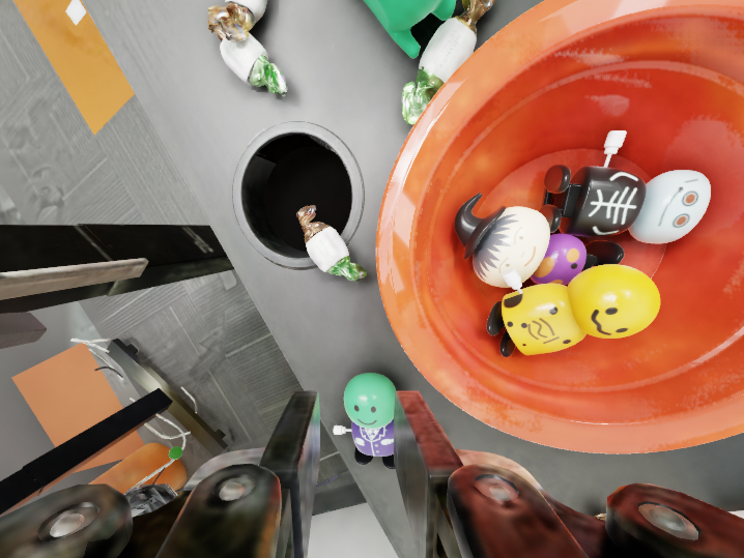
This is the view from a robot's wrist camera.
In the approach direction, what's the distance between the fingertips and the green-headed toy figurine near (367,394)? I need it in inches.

Roughly 3.7 inches.

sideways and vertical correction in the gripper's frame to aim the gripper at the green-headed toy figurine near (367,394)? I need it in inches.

Shift 0.4 inches right and 1.1 inches down.

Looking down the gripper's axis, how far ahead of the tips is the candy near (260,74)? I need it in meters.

Close to 0.103 meters.

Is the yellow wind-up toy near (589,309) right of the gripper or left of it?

Confirmed: right.

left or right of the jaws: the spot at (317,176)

My answer: left.

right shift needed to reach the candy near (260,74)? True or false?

false

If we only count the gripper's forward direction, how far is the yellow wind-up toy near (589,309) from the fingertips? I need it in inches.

Still 1.6 inches.

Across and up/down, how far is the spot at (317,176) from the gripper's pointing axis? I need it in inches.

Go 0.9 inches left and 4.4 inches up.

